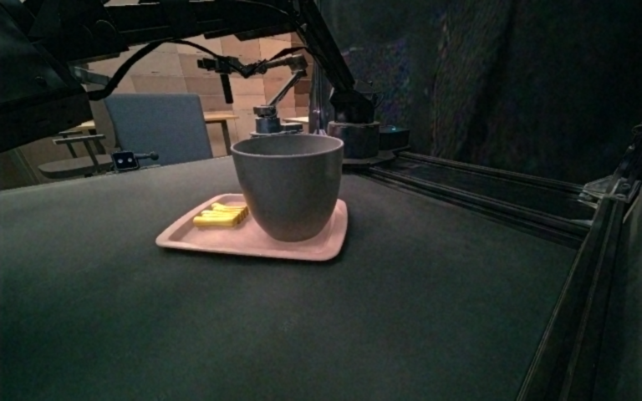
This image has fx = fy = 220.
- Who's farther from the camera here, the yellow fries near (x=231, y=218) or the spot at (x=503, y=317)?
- That would be the yellow fries near (x=231, y=218).
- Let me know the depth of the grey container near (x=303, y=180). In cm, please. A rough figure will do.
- Around 21 cm.
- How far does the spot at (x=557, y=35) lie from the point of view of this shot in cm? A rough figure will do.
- Maybe 34 cm.
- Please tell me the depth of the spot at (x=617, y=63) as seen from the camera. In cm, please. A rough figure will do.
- I'd say 31 cm.
